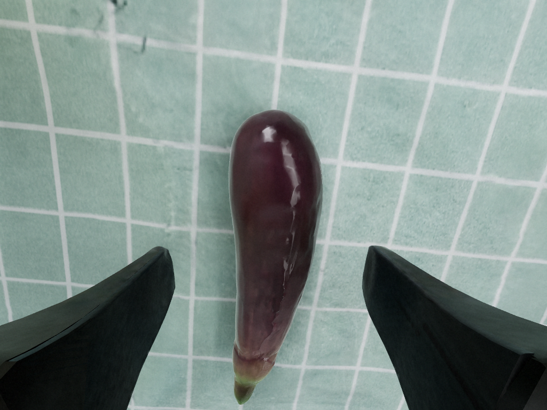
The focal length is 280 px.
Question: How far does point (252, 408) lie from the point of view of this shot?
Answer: About 20.1 centimeters

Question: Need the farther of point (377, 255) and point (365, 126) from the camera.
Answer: Point (365, 126)

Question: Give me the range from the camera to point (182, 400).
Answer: About 19.8 centimeters

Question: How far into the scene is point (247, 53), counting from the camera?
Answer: About 13.6 centimeters

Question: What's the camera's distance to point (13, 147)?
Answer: About 15.0 centimeters

